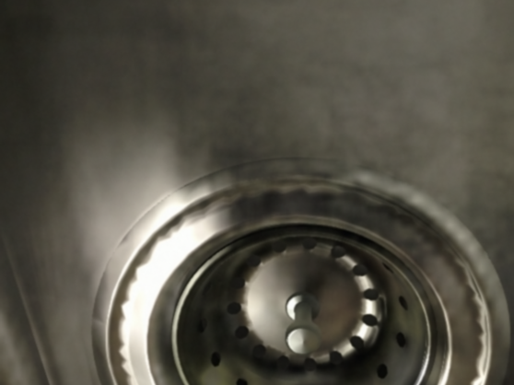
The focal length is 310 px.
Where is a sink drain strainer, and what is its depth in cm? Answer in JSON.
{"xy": [309, 310], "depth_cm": 11.8}
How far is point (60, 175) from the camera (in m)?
0.077
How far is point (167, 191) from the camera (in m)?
0.078
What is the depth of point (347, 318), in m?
0.125
